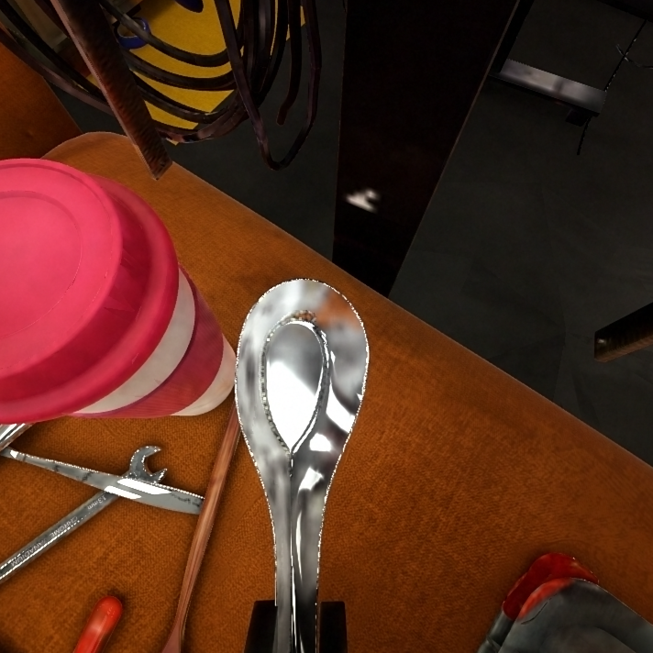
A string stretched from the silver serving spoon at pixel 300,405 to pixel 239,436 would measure 6.3 inches.
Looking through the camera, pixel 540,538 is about 9.8 inches away.
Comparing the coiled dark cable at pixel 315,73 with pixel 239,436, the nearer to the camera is the coiled dark cable at pixel 315,73.
